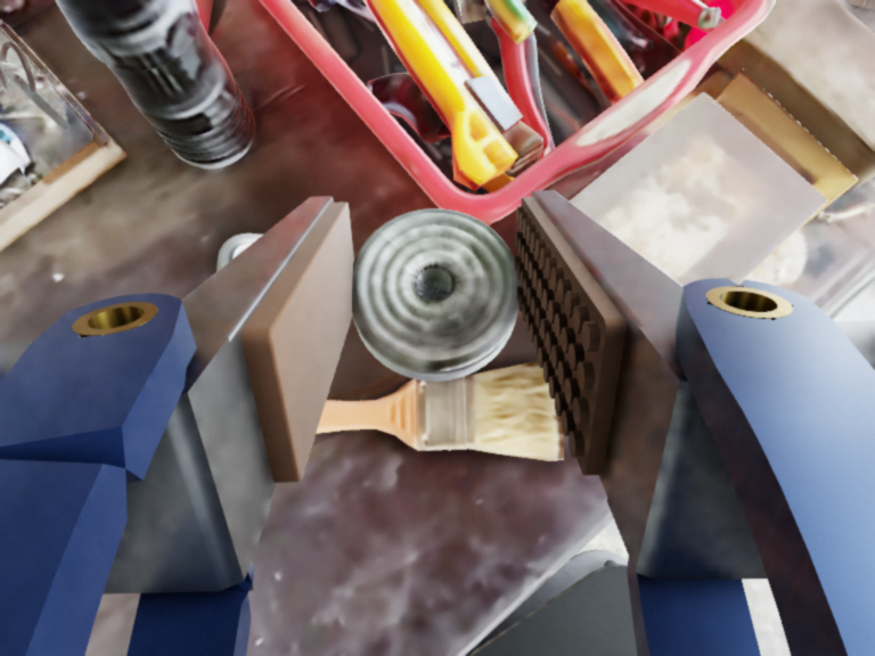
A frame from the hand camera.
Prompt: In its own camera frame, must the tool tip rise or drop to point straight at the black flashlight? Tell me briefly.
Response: Up, as the camera sees it.

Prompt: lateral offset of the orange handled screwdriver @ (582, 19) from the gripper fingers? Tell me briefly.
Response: Close to 8.2 cm to the right.

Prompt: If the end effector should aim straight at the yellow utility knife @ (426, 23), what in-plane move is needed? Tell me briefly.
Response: Go 0.3 cm to the left and 5.1 cm up.

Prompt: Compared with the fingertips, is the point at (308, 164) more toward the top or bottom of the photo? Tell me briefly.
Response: The point at (308, 164) is closer to the top edge than the fingertips.

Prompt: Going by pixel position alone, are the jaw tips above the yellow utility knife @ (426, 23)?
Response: No.

